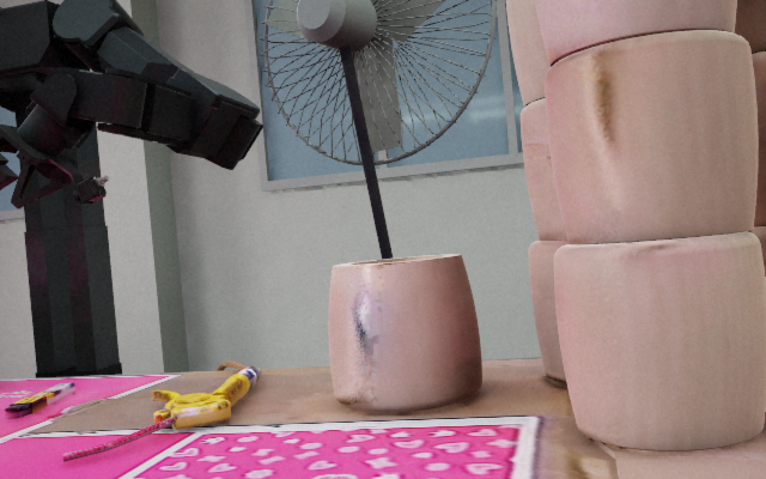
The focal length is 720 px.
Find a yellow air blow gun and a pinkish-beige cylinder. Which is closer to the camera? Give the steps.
Yellow air blow gun: at (236, 388), depth ≈ 70.4 cm
Pinkish-beige cylinder: at (419, 308), depth ≈ 61.6 cm
Depths: 61.6 < 70.4
Answer: pinkish-beige cylinder
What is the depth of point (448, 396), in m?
0.621
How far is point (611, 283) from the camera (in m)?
0.456
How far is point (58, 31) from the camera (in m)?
1.265
